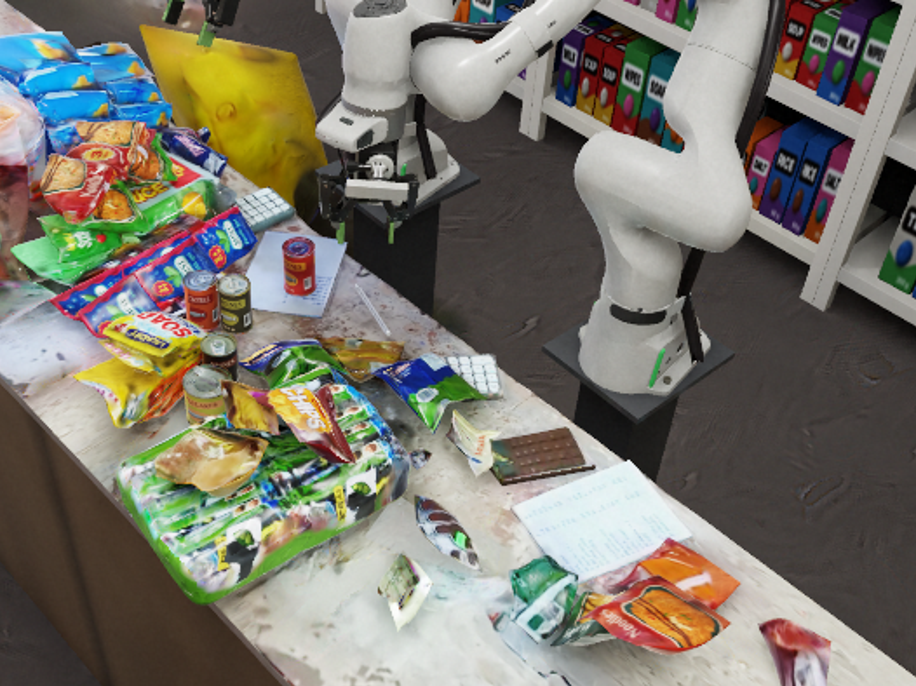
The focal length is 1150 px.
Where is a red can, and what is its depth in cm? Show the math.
Location: (300, 275)
Endpoints: (298, 237), (300, 297)
Size in the image = sqrt((300 - 298)**2 + (297 - 237)**2) = 60 px
Actual size ~ 10.1 cm
Distance from the camera = focal length * actual size / size in the image = 1150 * 10.1 / 60 = 193.6 cm
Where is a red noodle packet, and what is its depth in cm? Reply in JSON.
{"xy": [666, 605], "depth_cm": 140.0}
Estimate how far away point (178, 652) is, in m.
1.88
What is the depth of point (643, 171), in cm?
156.8
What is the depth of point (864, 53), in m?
3.09
